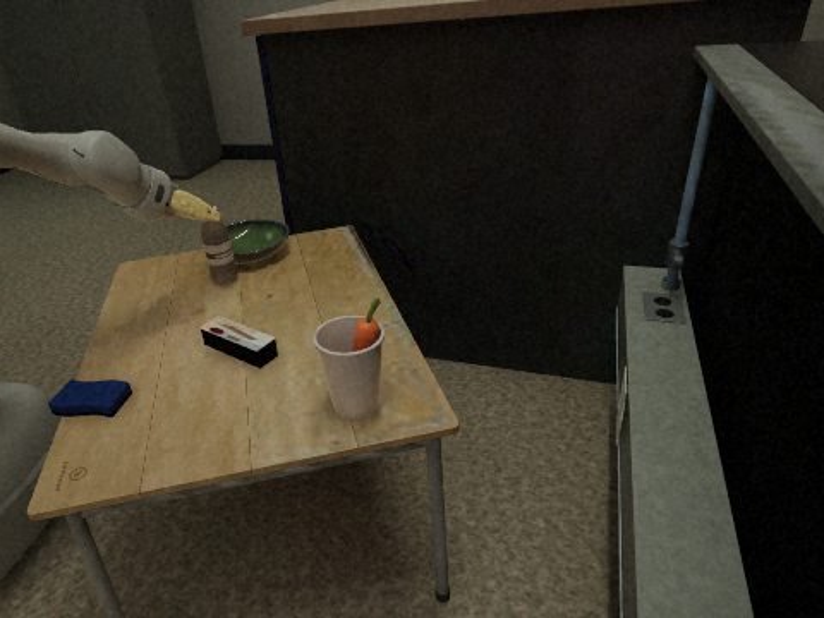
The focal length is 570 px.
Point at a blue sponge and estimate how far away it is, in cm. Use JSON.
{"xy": [96, 402], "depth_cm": 91.5}
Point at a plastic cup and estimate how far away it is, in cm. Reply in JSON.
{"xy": [352, 387], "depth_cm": 81.2}
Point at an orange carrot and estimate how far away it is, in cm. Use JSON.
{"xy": [364, 335], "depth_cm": 80.7}
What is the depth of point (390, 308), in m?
1.121
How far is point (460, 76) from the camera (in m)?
1.294
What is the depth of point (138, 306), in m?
1.231
